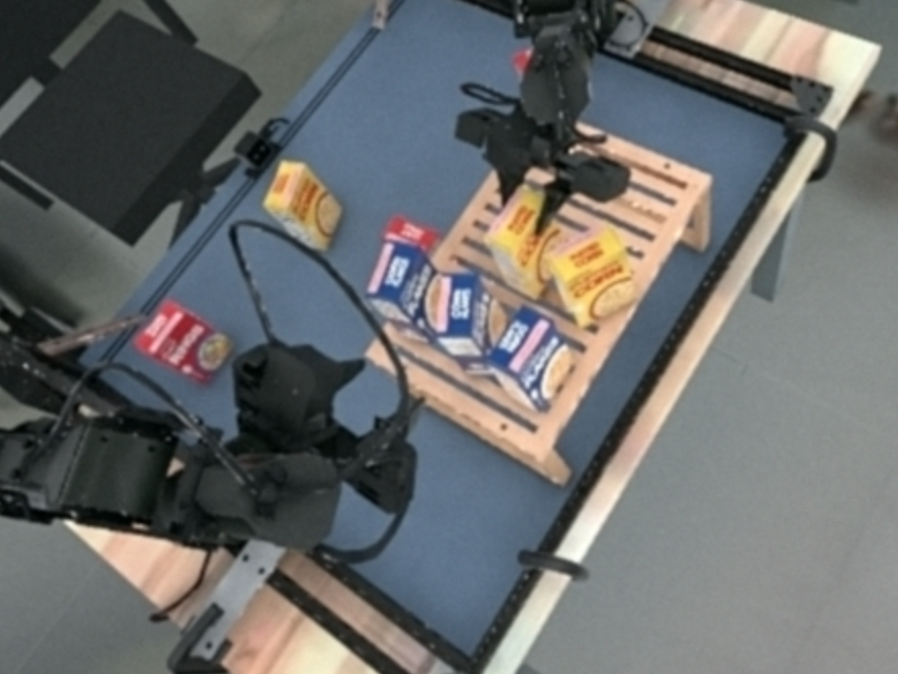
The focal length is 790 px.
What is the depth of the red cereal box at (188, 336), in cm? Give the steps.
Real size ≈ 7.6 cm
Edge pixels: (169, 366), (200, 319)
Size in pixels = sqrt((200 - 169)^2 + (366 - 319)^2) = 56 px
Distance from the camera = focal length * real size / size in pixels = 790 * 7.6 / 56 = 107.2 cm
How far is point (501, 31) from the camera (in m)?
1.328
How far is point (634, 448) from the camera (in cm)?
101.4
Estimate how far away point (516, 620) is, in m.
0.960
